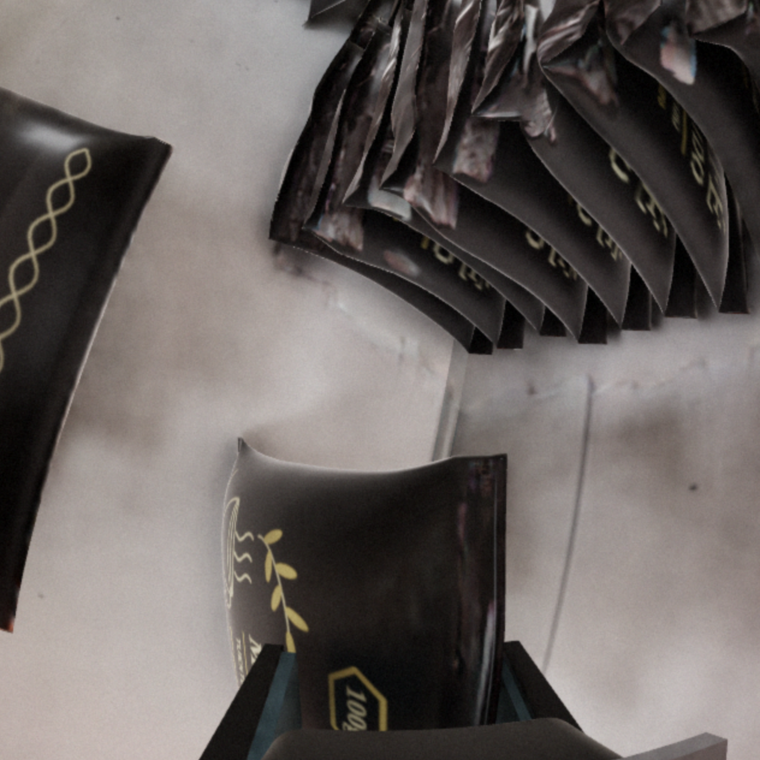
[request] how far do the fingers have to go forward to get to the spot at (308, 218)
[reply] About 7.2 centimetres
[request] Determine the left-right offset of the spot at (308, 218) from the fingertips.
[reply] 2.7 centimetres to the left
